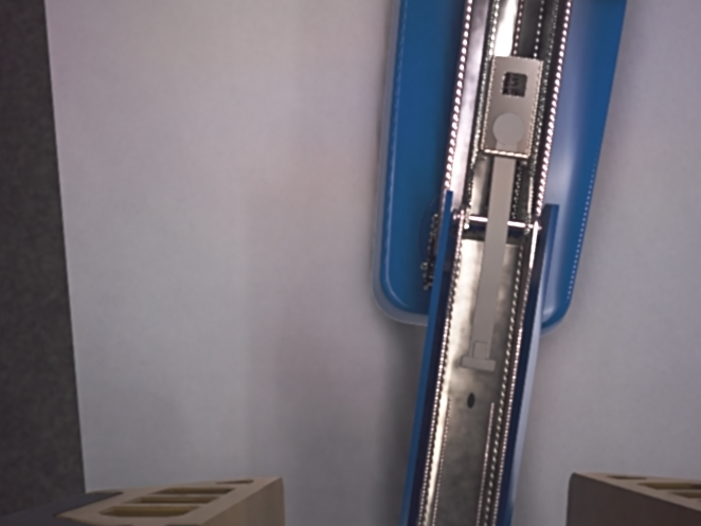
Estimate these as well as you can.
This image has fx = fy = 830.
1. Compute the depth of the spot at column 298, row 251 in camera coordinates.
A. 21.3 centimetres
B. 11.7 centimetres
A
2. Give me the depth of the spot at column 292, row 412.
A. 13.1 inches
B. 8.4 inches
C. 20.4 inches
B
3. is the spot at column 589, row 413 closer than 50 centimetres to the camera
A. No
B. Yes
B
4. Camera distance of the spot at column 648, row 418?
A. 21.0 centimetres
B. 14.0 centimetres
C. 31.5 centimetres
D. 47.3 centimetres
A
